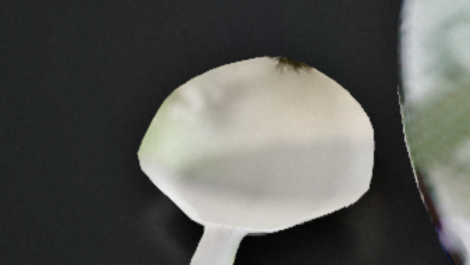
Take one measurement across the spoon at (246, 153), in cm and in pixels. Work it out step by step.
Physical span ≈ 3.0 cm
Edges: (166, 194), (355, 100)
Span in the image = √((355 - 166)² + (194 - 100)²) = 211 px
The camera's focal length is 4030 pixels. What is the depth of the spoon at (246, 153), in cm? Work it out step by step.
Distance from the camera = focal length · physical span / span in the image = 4030 · 3.0 / 211 = 57.3 cm
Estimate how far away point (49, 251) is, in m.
0.570
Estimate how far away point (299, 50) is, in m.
0.596
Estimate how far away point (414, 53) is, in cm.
55.8
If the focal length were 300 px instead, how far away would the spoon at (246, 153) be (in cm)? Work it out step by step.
Distance from the camera = focal length · physical span / span in the image = 300 · 3.0 / 211 = 4.3 cm
